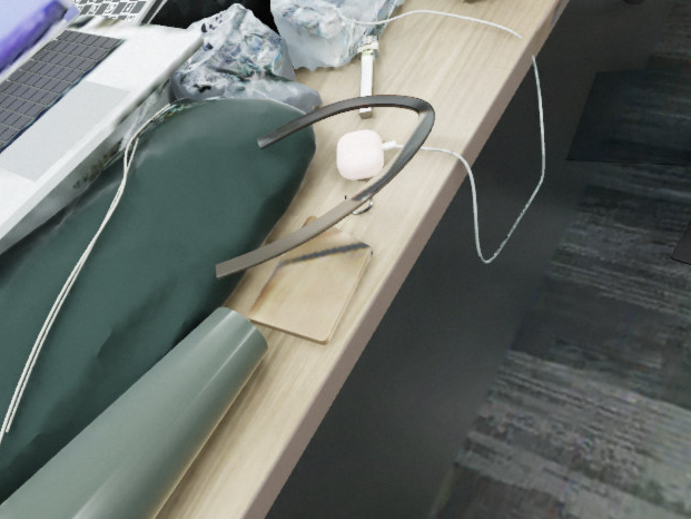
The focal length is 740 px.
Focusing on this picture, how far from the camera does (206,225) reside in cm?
67.3

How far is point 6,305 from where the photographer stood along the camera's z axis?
0.646 metres

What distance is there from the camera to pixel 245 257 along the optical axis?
59.6 centimetres

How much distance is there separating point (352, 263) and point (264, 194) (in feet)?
0.364

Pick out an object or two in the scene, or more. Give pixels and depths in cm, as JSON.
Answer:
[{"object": "slim white stick", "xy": [368, 51], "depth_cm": 85.7}, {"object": "flat beige square", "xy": [309, 273], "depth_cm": 67.6}, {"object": "sage-green cup", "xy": [166, 430], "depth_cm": 54.3}, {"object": "pale pink case", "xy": [358, 149], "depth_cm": 73.9}]

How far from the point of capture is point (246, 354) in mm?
597

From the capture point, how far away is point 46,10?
33.77 inches

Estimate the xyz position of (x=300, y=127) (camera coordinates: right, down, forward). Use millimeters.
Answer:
(-41, -122, 684)

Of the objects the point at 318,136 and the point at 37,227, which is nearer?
the point at 37,227

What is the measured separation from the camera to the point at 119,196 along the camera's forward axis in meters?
0.679

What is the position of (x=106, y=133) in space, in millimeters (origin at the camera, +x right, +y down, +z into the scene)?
(-231, -122, 707)

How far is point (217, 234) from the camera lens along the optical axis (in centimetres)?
66.9

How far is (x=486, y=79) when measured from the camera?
0.791 m

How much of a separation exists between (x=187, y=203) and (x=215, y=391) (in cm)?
19.5

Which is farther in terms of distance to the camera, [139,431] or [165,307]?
[165,307]

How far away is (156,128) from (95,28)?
188 mm

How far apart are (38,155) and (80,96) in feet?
0.288
